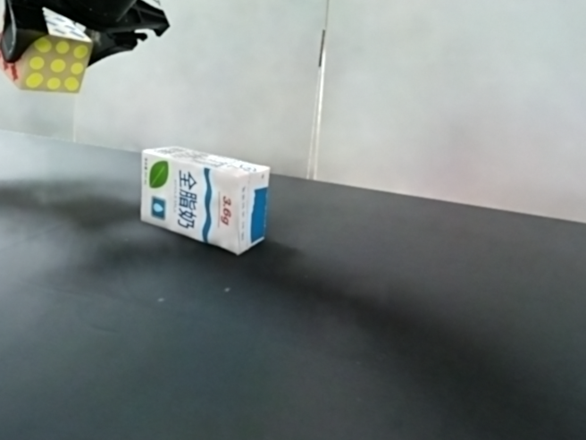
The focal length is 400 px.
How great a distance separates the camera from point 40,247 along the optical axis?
0.299m

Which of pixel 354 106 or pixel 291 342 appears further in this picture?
pixel 354 106

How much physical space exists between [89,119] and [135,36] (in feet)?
1.120

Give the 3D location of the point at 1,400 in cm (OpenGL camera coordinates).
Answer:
(-11.9, -7.1, -17.4)

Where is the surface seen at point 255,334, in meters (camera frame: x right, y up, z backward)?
(-0.021, -0.059, -0.230)

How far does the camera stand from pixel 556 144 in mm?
475

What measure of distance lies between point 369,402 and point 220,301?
4.16 inches

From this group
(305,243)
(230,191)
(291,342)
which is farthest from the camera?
(305,243)

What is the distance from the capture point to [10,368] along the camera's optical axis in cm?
19.0

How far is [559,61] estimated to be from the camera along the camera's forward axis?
445mm

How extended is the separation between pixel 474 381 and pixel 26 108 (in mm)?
769

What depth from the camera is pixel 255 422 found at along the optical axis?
17.8 cm

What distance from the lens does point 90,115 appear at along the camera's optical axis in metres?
0.639

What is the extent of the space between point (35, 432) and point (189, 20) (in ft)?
1.745

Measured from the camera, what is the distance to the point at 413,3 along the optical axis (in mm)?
461

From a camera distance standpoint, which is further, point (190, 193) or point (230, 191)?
point (190, 193)

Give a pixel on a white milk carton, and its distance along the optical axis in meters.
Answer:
(187, 195), 0.330 meters

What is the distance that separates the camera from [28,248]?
29.6cm
